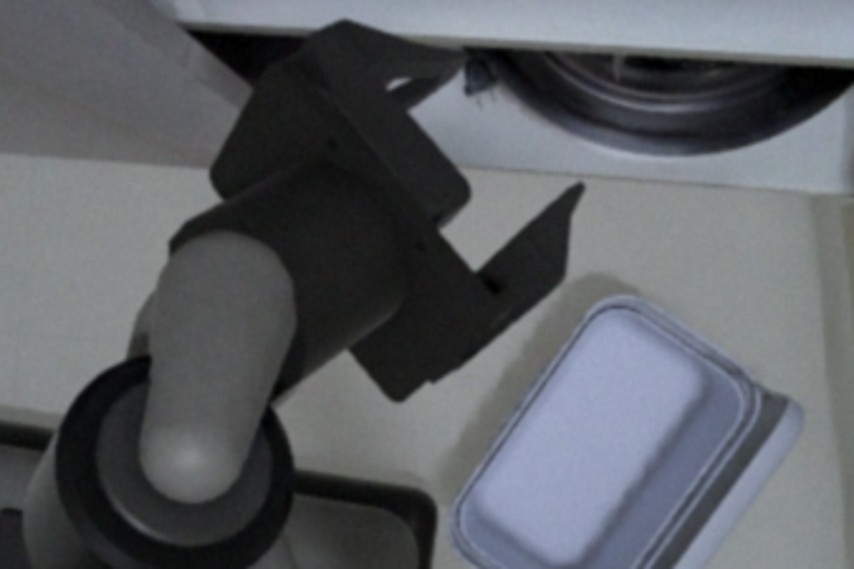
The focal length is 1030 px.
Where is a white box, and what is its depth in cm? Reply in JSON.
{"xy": [653, 418], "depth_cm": 94.5}
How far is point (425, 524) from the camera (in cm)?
87.9
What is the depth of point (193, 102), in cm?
58.5
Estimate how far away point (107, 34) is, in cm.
43.9
